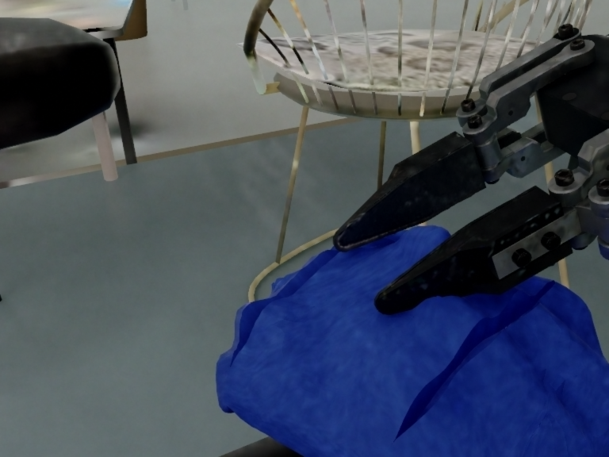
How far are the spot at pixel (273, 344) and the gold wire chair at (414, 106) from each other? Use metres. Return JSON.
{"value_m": 0.626}
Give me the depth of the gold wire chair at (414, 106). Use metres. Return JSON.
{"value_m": 0.788}
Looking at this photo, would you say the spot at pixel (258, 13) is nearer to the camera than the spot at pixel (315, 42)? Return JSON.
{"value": true}
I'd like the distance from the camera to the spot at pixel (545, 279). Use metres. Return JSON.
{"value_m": 0.236}
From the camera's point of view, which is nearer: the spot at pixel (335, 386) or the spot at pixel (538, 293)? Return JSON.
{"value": "spot at pixel (335, 386)"}
